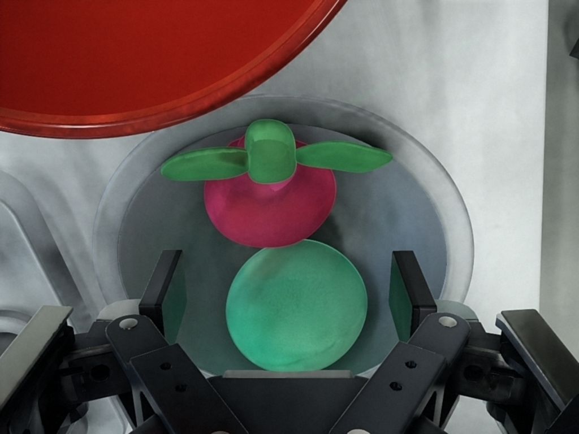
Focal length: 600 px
Euclidean distance the round green toy near column 319, row 295 to the point at column 182, row 44: 14.1 cm
range to the round green toy near column 319, row 295: 26.5 cm
depth excess of the point at column 372, row 138 over the point at column 182, row 44: 6.9 cm
measured depth of the point at column 395, row 363: 13.6 cm
the point at column 395, row 238 z distance from camera: 30.1 cm
the point at column 56, row 390 distance from lens: 15.5 cm
farther one between the point at column 248, row 55 and the point at column 389, row 242: The point at column 389, row 242
